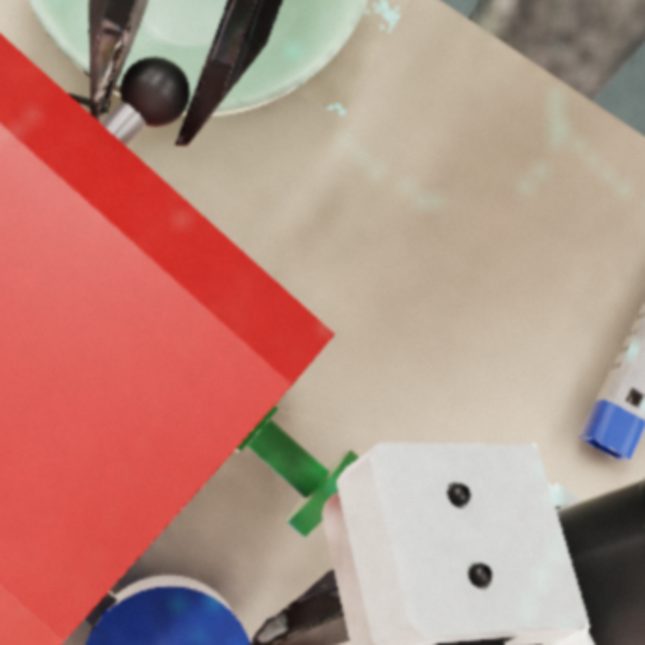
Question: Checking: how far is the barbecue at <6, 475> from pixel <234, 365> in centimetres? Leave out the unit.
Answer: 7.0

Question: What's the distance to the perforated grey tube at <614, 417> from the camera position in centimetres? Leave out the unit.
Answer: 54.1

Question: How far from the camera would you say the barbecue at <6, 475> is in centimetres? Leave out the unit.
Answer: 39.1

Question: distance the perforated grey tube at <614, 417> and pixel <4, 447>
[centimetres] Leave out the unit.
Answer: 25.0

Question: Tell me the distance from the viewpoint to pixel <199, 464>. [centimetres] Leave out the unit.
Answer: 39.8

Question: Could you estimate how far pixel <397, 358> is from the camera in centimetres? Leave out the unit.
Answer: 55.1

Question: Which is nearer in depth, pixel <234, 365> or pixel <429, 159>?
Answer: pixel <234, 365>

